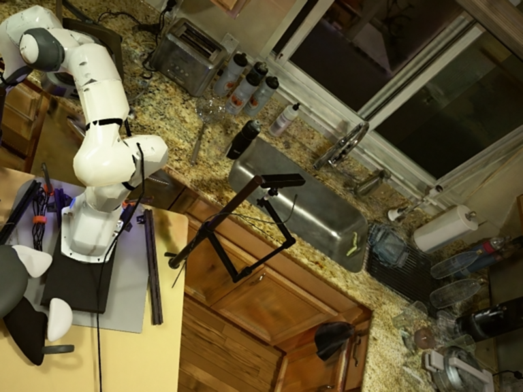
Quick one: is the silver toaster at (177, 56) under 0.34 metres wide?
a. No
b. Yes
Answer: b.
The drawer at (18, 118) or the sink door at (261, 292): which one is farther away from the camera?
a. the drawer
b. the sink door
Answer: b.
